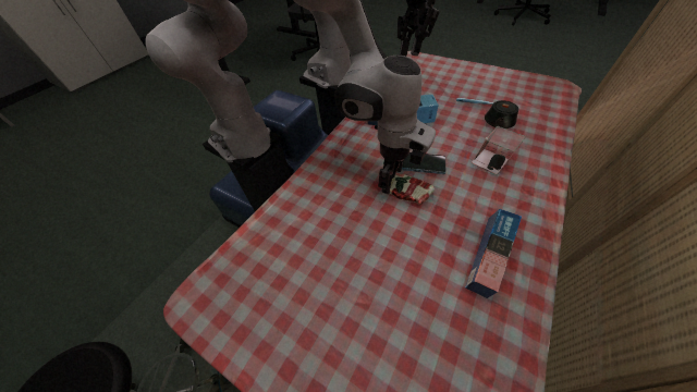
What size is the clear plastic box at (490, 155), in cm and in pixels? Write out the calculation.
Actual size ≈ 7.8 cm
Opposite edges: (479, 150), (506, 163)
Size in pixels = √((506 - 479)² + (163 - 150)²) = 30 px
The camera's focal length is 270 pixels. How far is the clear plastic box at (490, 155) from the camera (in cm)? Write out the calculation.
Distance = focal length · actual size / size in pixels = 270 · 7.8 / 30 = 70.2 cm
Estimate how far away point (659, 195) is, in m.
0.766
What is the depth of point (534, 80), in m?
1.082
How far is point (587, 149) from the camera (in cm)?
152.3
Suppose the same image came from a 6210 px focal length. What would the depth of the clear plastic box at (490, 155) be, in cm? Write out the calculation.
Distance = focal length · actual size / size in pixels = 6210 · 7.8 / 30 = 1614.6 cm
